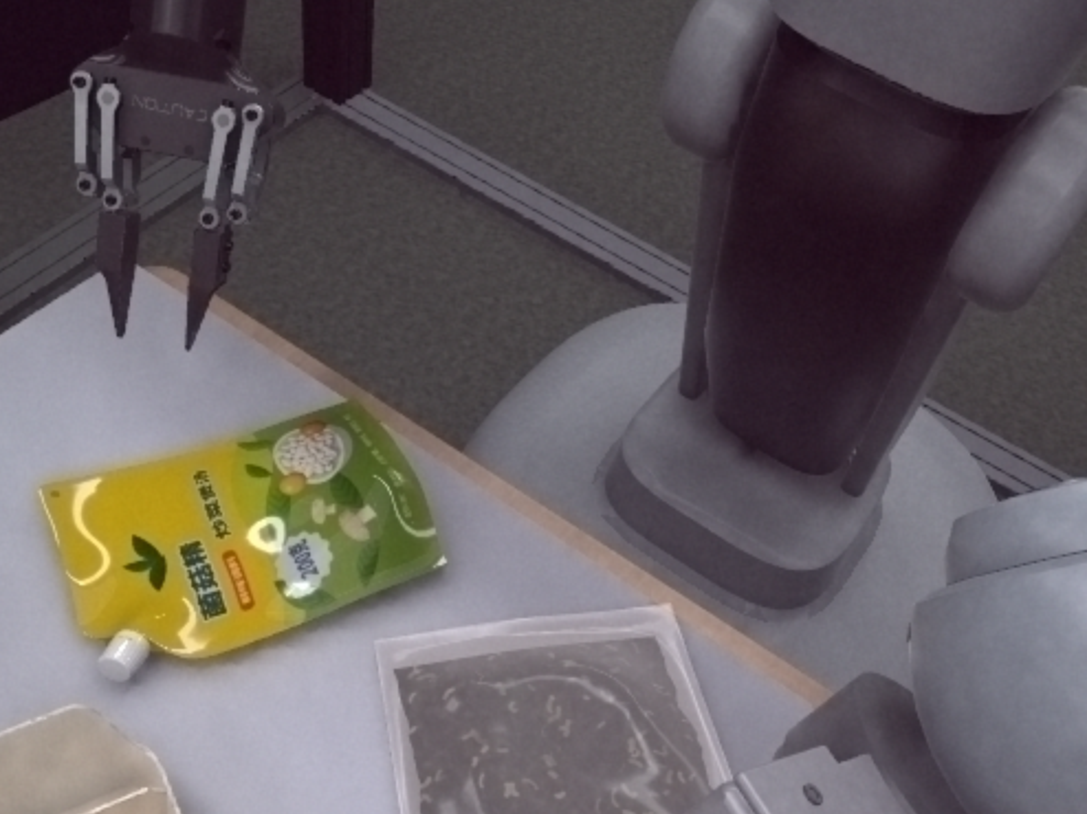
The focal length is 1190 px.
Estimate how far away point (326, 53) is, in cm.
188.0
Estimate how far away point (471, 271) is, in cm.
176.6
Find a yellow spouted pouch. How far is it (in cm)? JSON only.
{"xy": [258, 502], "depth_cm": 70.5}
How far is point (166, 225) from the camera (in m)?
1.75
